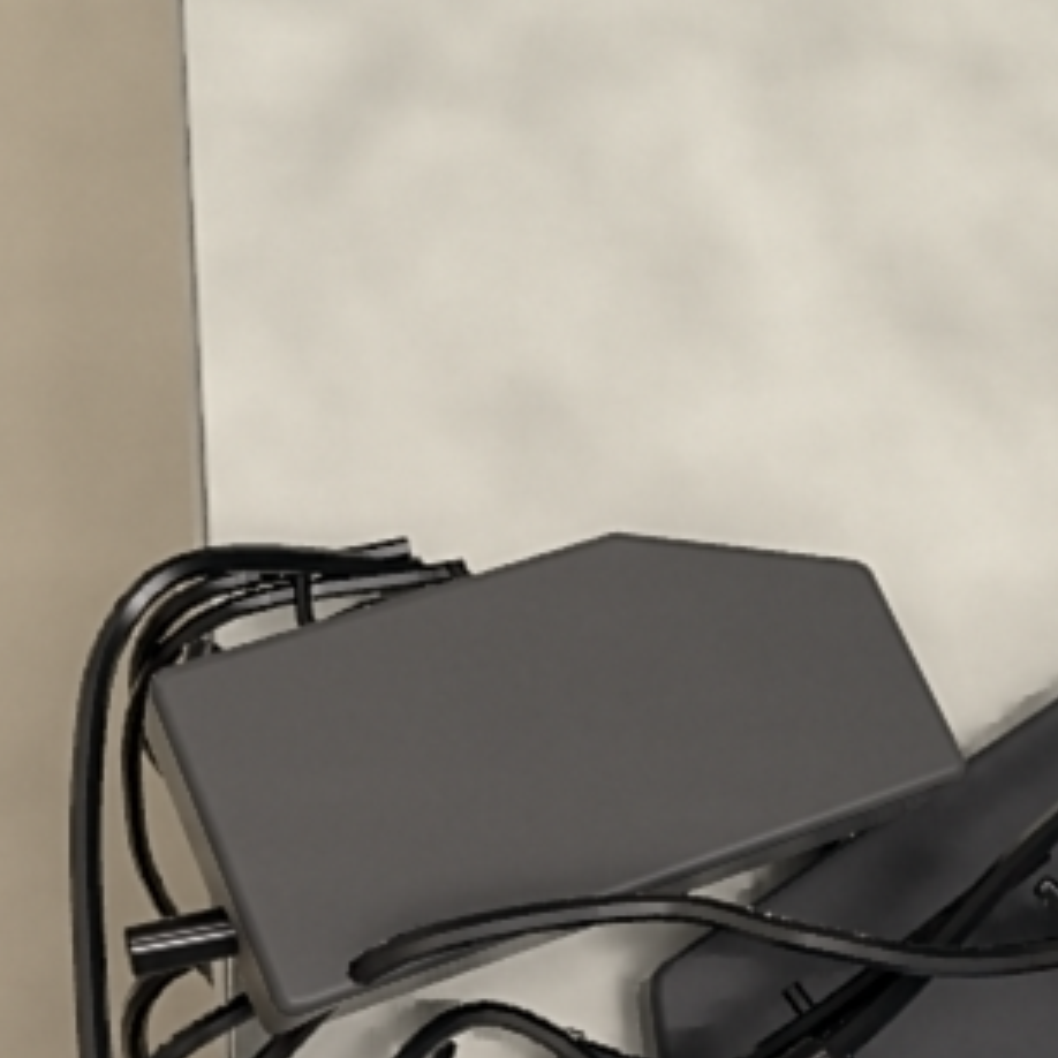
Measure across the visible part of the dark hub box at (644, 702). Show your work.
Actual size ≈ 14.7 cm
Edges: (197, 863), (891, 614)
Apparent size = √((891 - 197)² + (863 - 614)²) = 737 px
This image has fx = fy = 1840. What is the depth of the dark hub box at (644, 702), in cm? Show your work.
Depth = focal length · actual size / apparent size = 1840 · 14.7 / 737 = 36.7 cm
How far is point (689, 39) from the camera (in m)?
0.462
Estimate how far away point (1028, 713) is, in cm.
41.2
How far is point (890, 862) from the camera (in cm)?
37.8
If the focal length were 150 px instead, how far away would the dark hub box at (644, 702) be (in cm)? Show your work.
Depth = focal length · actual size / apparent size = 150 · 14.7 / 737 = 3.0 cm
